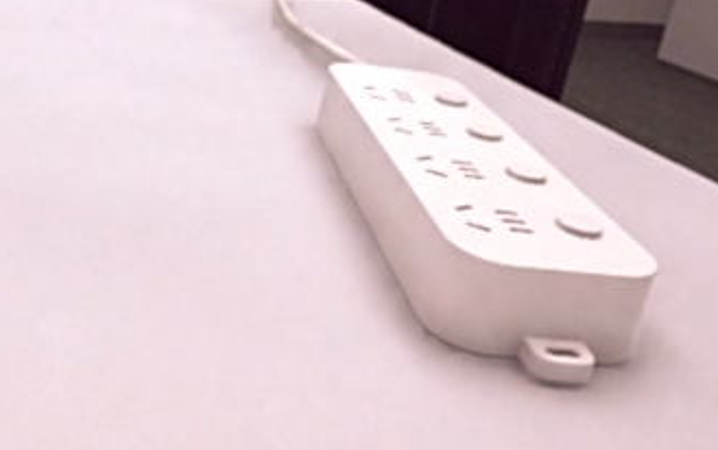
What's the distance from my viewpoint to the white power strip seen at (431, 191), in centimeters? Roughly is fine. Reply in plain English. Along the camera's viewing axis, the white power strip seen at (431, 191) is 31 cm out.
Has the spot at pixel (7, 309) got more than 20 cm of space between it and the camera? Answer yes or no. yes
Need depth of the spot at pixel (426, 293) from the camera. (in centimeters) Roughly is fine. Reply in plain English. The distance between the camera and the spot at pixel (426, 293) comes out to 29 cm.
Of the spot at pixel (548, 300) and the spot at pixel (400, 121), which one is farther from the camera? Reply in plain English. Out of the spot at pixel (400, 121) and the spot at pixel (548, 300), the one further from the camera is the spot at pixel (400, 121).
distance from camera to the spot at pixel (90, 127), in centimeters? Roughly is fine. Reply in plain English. The scene depth at the spot at pixel (90, 127) is 38 cm.
